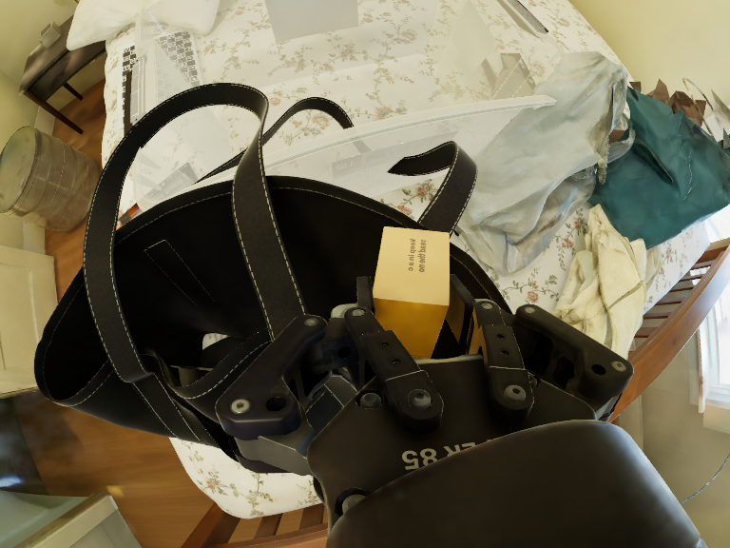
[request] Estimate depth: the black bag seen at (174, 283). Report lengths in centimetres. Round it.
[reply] 28 centimetres
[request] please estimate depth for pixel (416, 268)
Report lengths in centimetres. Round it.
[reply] 16 centimetres
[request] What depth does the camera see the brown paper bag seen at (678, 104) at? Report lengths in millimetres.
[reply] 343 millimetres
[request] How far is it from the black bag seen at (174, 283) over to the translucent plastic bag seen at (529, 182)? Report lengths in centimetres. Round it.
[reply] 43 centimetres
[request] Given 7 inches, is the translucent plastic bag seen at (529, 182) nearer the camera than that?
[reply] no
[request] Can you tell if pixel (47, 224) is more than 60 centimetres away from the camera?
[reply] yes
